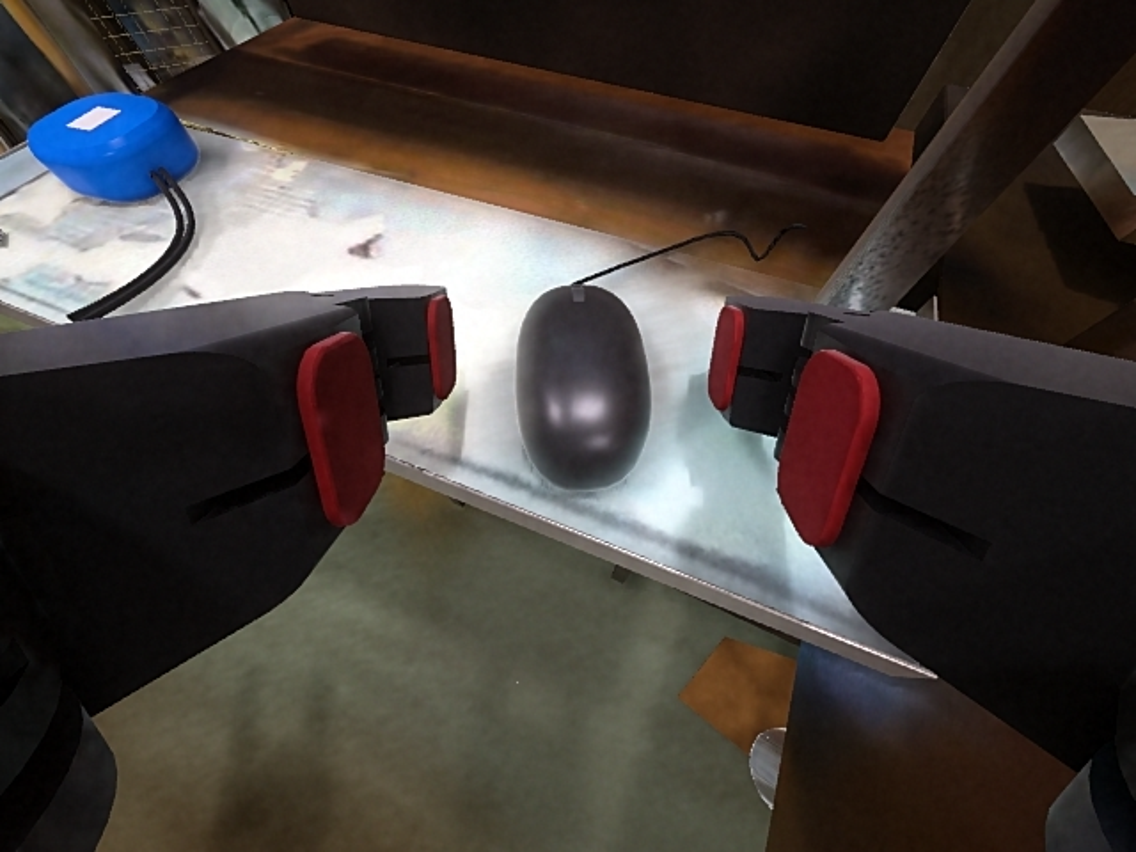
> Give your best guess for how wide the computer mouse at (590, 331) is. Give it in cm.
about 5.5 centimeters
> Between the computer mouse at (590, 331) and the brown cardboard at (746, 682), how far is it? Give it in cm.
about 109.2 centimeters
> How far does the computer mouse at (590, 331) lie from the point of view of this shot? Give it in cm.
about 16.9 centimeters
